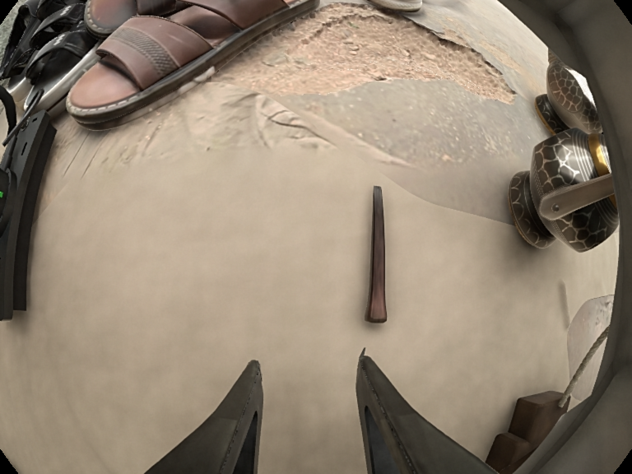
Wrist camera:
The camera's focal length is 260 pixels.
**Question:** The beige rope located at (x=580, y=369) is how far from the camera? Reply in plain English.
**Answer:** Its depth is about 0.112 m.

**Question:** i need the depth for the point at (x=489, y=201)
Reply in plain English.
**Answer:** Around 0.186 m.

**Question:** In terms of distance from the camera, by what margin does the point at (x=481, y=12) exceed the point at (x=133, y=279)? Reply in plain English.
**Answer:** Just about 0.153 m.

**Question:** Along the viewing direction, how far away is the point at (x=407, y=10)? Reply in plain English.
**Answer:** Depth: 0.244 m.

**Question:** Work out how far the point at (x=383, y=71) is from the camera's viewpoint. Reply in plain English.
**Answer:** The point at (x=383, y=71) sits about 0.219 m away.

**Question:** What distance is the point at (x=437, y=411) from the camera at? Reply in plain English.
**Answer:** 0.142 m.

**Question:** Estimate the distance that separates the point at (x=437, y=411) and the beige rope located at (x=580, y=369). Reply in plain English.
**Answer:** Roughly 0.131 m.

